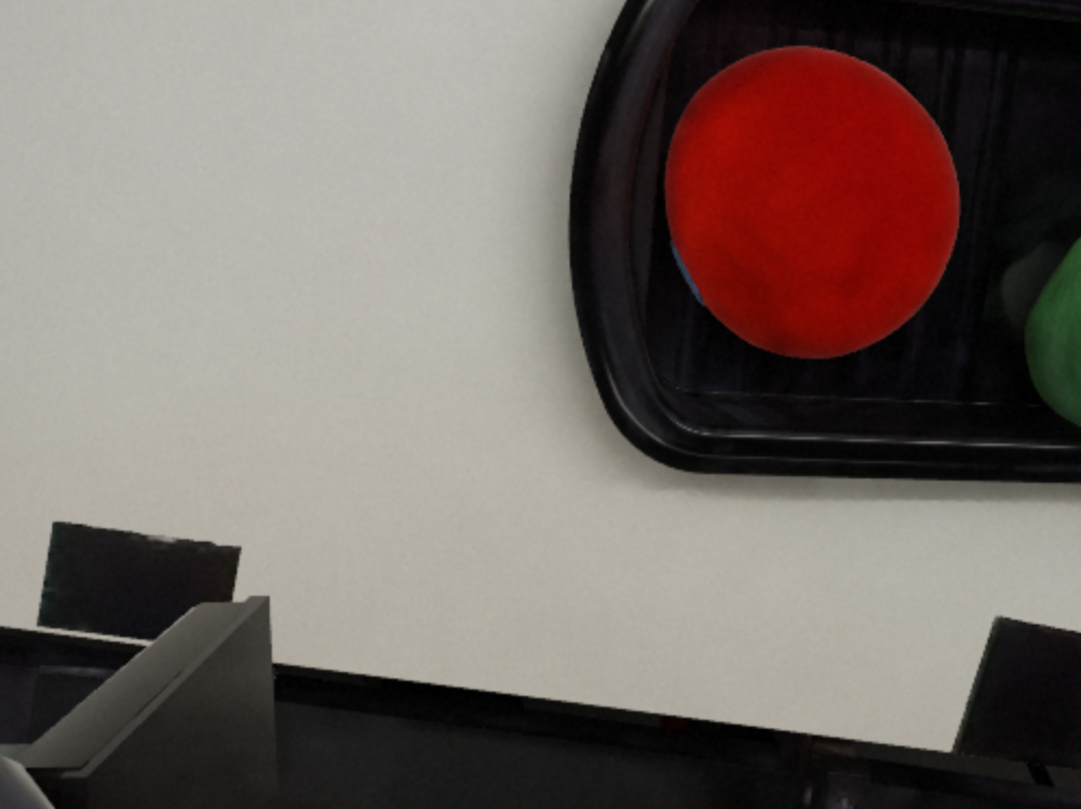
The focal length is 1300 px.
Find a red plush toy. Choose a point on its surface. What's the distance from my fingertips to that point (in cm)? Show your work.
Where the fingertips would meet: at (711, 656), depth ≈ 14.1 cm
Red plush toy: at (777, 218), depth ≈ 31.5 cm
Forward = object depth − fingertip depth = 31.5 − 14.1 = 17.4 cm
Right of the fingertips ≈ 1.4 cm
Down from the fingertips ≈ -5.8 cm
Total distance = √(forward² + right² + down²) = √(17.4² + 1.4² + (-5.8)²) = 18.4 cm
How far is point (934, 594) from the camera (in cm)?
42.9
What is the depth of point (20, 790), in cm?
8.2
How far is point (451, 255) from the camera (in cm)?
37.1
